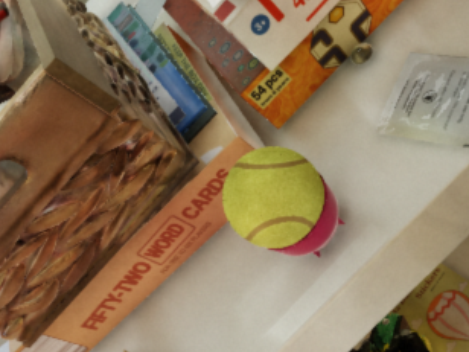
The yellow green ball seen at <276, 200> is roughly 0.060 metres across.
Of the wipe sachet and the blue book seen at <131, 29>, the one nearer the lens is the wipe sachet.
